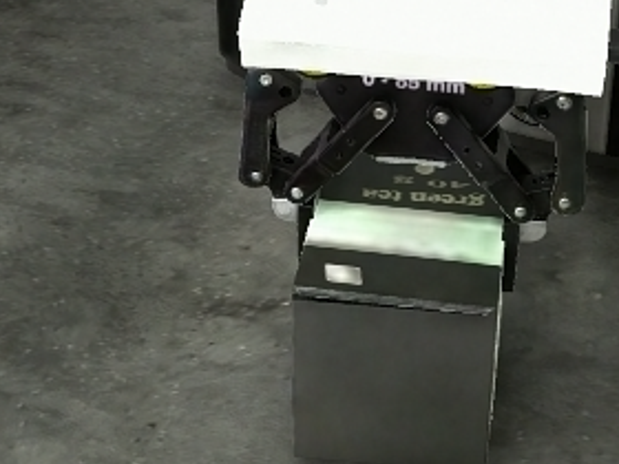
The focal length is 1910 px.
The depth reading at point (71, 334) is 36.3 inches.
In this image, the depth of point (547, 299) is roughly 37.3 inches.
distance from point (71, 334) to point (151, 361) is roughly 1.8 inches
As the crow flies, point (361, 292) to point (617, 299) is 8.1 inches.
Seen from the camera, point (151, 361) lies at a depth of 35.6 inches.
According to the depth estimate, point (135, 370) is 35.3 inches from the camera.
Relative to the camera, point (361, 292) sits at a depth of 31.0 inches.
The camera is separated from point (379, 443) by 32.6 inches.
